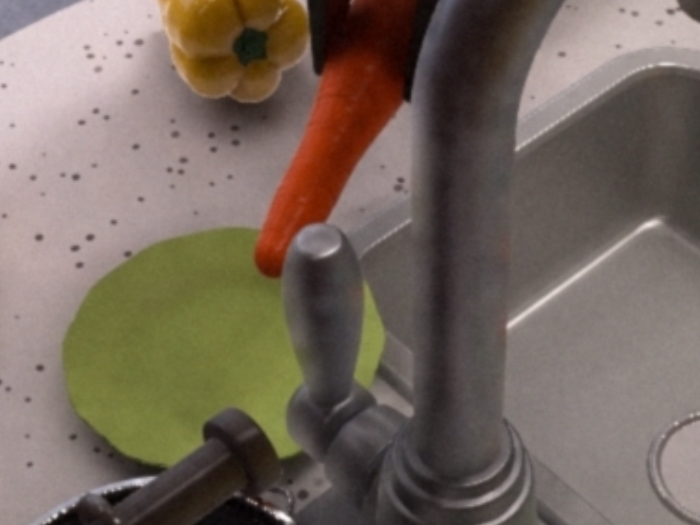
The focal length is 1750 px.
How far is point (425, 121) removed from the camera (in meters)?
0.338

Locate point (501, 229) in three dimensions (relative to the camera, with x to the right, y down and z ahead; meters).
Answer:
(0.031, -0.007, 0.359)

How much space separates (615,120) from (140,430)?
0.218 meters

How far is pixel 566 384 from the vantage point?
621 millimetres

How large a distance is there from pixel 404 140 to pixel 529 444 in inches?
4.48

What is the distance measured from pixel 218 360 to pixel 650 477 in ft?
0.512

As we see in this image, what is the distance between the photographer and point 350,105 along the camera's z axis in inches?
19.96

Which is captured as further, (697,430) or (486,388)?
(697,430)

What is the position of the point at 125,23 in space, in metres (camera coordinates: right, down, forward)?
(-0.085, -0.091, 0.662)

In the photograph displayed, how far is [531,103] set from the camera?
624 mm

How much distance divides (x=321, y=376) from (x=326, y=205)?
0.058m

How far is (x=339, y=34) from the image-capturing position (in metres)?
0.529

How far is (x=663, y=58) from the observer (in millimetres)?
630

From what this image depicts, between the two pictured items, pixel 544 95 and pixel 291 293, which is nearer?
pixel 291 293

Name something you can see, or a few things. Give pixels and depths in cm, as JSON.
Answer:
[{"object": "spout", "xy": [449, 129], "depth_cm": 33.5}, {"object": "faucet lever", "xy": [321, 283], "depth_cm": 42.7}, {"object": "yellow bell pepper", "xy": [220, 34], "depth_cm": 59.6}]

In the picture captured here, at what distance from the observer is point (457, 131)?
335mm

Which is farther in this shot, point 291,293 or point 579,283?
point 579,283

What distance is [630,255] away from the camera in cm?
66.2
